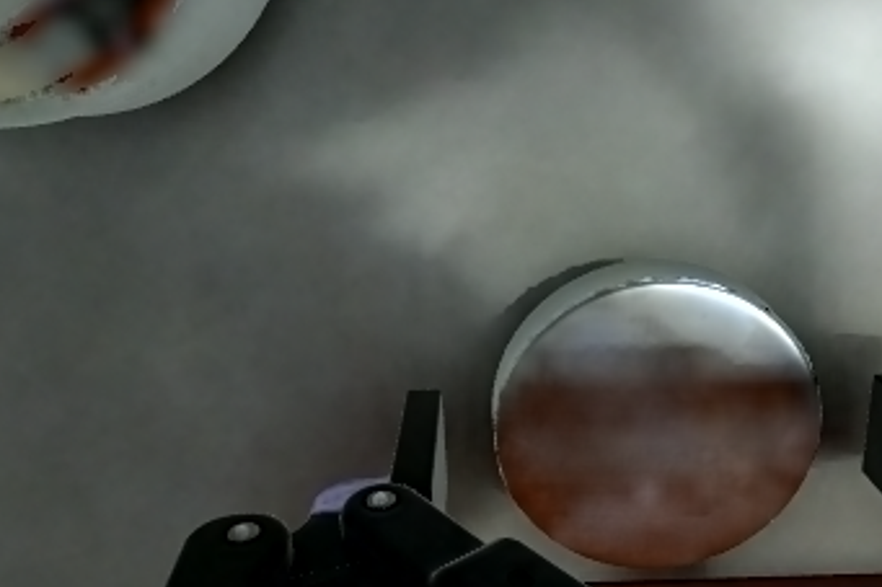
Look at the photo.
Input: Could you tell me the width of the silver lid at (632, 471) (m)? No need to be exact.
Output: 0.06 m
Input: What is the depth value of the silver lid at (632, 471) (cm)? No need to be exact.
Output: 16 cm
